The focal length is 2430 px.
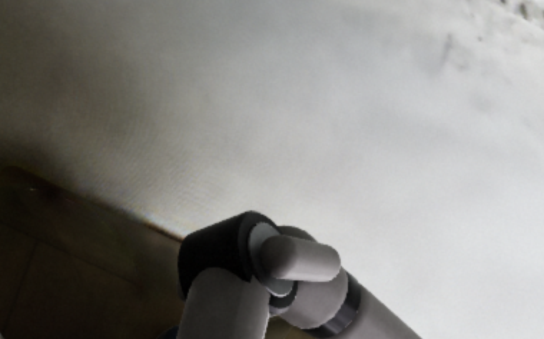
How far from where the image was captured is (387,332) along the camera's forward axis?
2110mm

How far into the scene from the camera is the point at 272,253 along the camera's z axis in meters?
1.958

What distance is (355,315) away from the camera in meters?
2.082

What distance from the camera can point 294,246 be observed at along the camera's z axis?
6.445 feet

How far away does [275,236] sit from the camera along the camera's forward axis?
1.968 meters

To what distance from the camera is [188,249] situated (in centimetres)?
197.9

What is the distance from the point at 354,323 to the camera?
208.2 cm

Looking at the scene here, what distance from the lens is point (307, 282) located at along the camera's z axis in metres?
2.030

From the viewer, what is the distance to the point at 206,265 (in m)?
1.960
